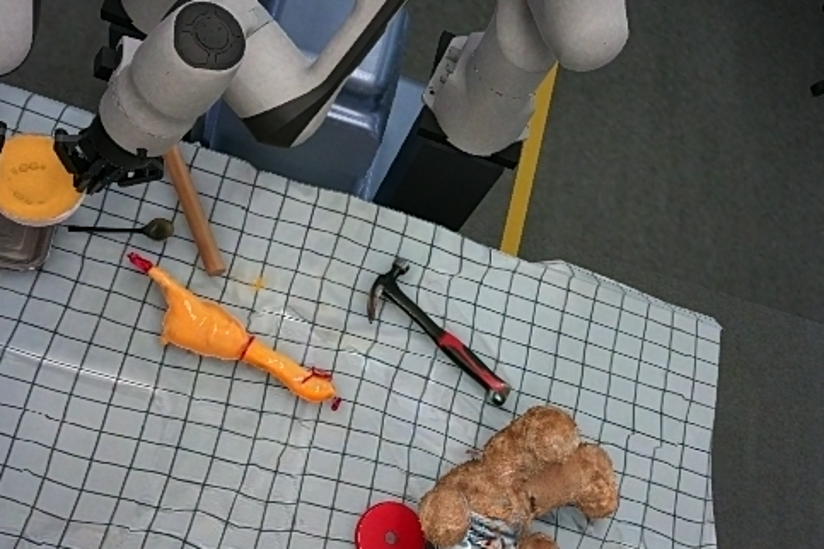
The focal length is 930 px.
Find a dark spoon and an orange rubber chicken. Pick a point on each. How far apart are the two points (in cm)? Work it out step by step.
Dark spoon: at (164, 227), depth ~ 128.0 cm
Orange rubber chicken: at (214, 336), depth ~ 119.1 cm
Difference in the image plane ~ 17.4 cm
Depth difference = 128.0 - 119.1 = 8.9 cm
Straight-line distance = sqrt(difference in the image plane**2 + depth difference**2) = sqrt(17.4**2 + 8.9**2) = 19.5 cm
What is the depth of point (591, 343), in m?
1.439
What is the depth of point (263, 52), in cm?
94.7
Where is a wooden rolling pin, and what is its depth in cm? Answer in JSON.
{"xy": [176, 161], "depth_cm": 130.0}
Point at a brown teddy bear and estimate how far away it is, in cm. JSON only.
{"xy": [528, 488], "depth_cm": 120.8}
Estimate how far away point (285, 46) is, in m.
0.963
